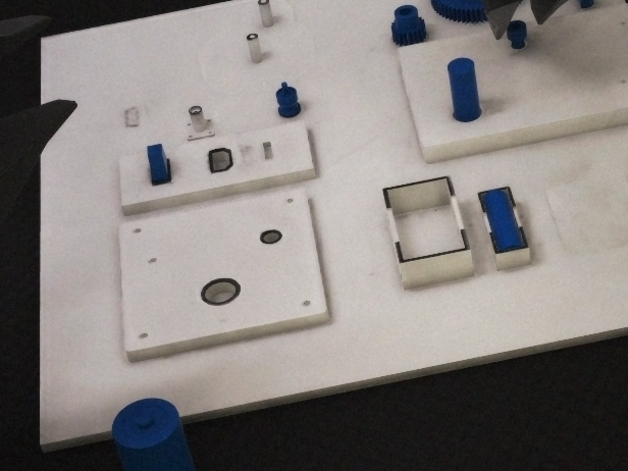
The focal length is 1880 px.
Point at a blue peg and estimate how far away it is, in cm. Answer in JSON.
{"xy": [466, 113], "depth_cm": 111.7}
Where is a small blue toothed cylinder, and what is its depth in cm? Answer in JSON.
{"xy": [411, 21], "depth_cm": 120.3}
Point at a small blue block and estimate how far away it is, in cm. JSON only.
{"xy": [157, 171], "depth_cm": 111.9}
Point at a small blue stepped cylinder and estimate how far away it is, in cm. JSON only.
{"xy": [515, 31], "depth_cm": 116.0}
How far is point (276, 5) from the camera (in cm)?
126.9
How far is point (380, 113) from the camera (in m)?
1.160
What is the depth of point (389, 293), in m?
1.032
